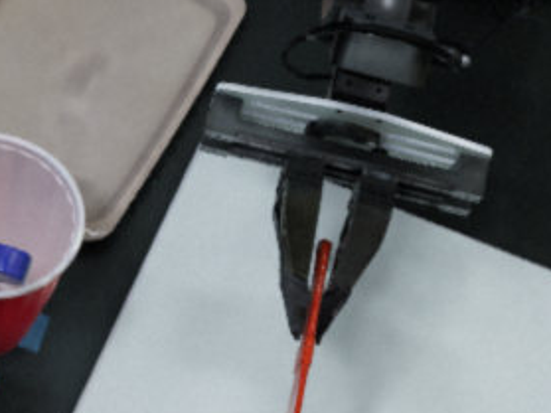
Input: So how far is the red knife at 320,265 from point 202,107? Give it in cm. Leave out the unit.
Output: 22.4
Input: So how far is point 111,354 from point 267,400? Give it in cm. Leave out the unit.
Output: 9.1
Input: So how far is point 326,10 from point 512,263? Give it in cm. Leave out the unit.
Output: 22.2
